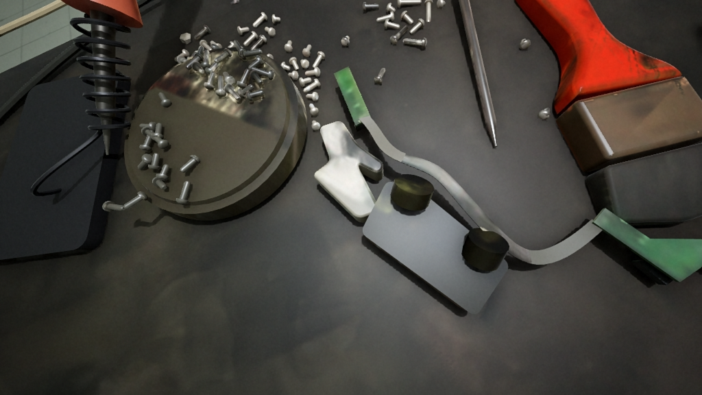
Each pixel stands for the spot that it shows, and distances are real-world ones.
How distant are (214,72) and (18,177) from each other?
0.146m

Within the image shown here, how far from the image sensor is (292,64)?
163 mm

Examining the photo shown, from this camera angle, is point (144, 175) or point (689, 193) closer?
point (689, 193)

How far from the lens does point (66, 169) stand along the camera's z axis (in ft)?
0.515

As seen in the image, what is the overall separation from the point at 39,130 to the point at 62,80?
40 millimetres

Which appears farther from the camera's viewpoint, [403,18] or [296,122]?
[403,18]

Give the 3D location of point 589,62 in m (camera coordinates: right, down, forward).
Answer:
(0.112, -0.064, 0.119)

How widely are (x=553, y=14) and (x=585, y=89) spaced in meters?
0.052

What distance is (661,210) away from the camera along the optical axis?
0.104 metres

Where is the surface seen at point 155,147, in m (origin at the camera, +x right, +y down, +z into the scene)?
(-0.107, -0.028, 0.138)

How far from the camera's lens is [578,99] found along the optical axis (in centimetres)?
11.9

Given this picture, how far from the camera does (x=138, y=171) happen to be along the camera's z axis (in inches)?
5.34

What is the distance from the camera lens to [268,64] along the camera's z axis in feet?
0.482

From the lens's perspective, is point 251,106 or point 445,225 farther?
point 251,106

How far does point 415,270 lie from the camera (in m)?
0.107

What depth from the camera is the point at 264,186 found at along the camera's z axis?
0.129 metres

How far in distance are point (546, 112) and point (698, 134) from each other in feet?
0.175
